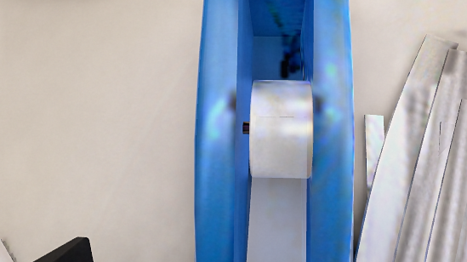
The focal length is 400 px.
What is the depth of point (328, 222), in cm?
14.9
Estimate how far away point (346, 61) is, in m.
0.152
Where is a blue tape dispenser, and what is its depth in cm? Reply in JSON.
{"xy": [270, 178], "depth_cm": 13.1}
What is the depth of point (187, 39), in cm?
25.6
